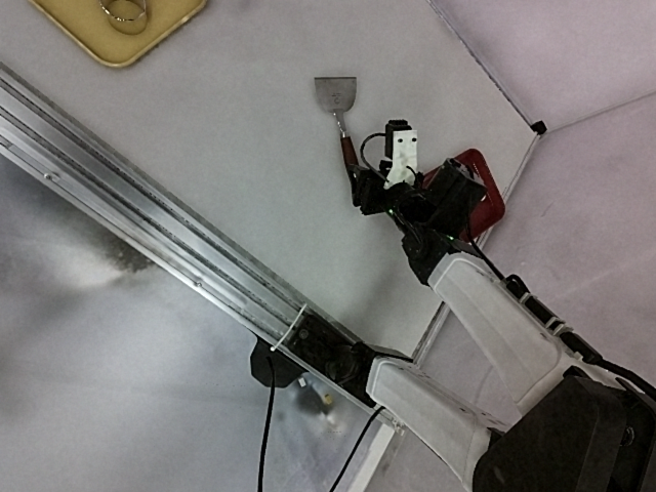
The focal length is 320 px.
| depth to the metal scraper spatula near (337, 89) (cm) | 61.8 |
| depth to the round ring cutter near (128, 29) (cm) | 49.2 |
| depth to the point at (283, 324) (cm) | 55.5 |
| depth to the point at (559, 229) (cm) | 62.4 |
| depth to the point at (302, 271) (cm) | 58.6 |
